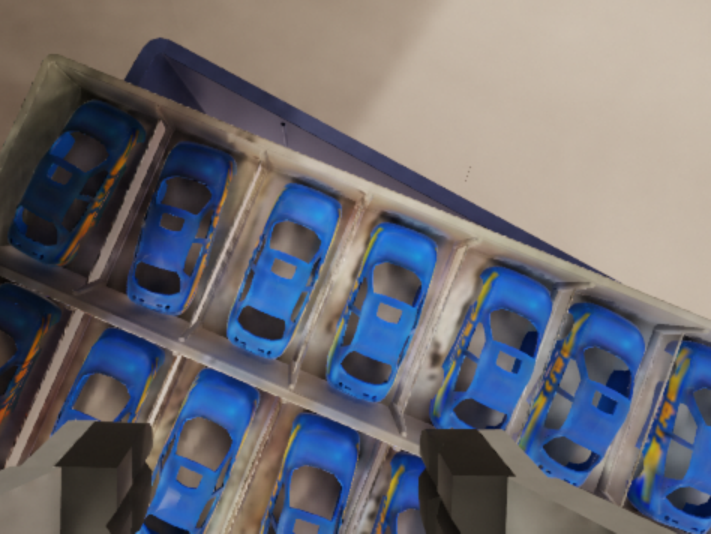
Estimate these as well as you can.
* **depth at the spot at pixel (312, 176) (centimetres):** 33.2
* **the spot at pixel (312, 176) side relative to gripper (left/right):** right
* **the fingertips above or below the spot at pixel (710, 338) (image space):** below
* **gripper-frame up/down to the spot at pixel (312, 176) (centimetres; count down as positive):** -6.8
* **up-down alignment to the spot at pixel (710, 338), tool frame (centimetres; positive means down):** 4.8
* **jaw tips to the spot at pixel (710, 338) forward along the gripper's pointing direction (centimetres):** 23.1
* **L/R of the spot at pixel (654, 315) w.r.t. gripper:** right
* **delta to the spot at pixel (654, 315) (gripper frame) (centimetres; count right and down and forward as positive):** (25.8, 3.2, 23.3)
